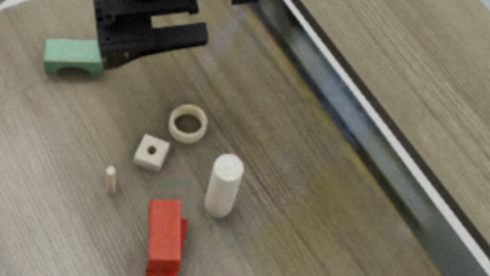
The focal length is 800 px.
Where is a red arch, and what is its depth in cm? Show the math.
Location: (161, 223)
Opposite edges: (164, 199), (164, 270)
Apparent size = 270 − 199 = 71 px
Physical size ≈ 6.5 cm
Depth = focal length × physical size / apparent size = 800 × 6.5 / 71 = 73.2 cm
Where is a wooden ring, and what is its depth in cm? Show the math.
Location: (192, 138)
Opposite edges: (168, 123), (207, 123)
Apparent size = 207 − 168 = 39 px
Physical size ≈ 4.2 cm
Depth = focal length × physical size / apparent size = 800 × 4.2 / 39 = 86.2 cm
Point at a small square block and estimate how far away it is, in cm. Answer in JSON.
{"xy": [153, 144], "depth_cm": 84.6}
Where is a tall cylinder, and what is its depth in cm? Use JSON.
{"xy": [233, 166], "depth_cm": 76.1}
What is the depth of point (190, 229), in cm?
81.5
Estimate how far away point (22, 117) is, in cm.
85.6
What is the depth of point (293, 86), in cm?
93.2
